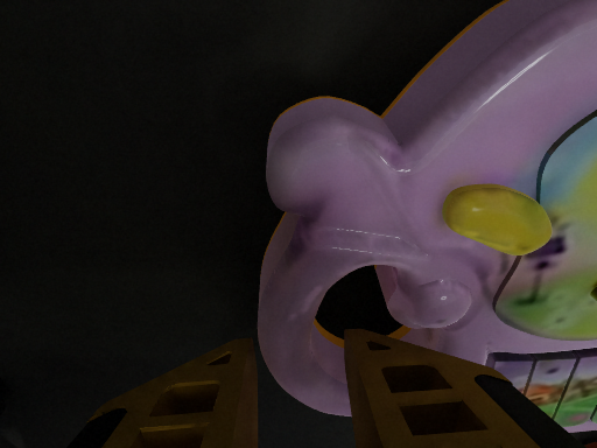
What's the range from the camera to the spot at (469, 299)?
0.077 meters

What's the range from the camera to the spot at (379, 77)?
0.093 meters

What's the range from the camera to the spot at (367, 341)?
0.085 meters

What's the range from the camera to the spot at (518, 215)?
0.061 meters

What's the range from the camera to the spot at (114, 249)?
0.116 meters

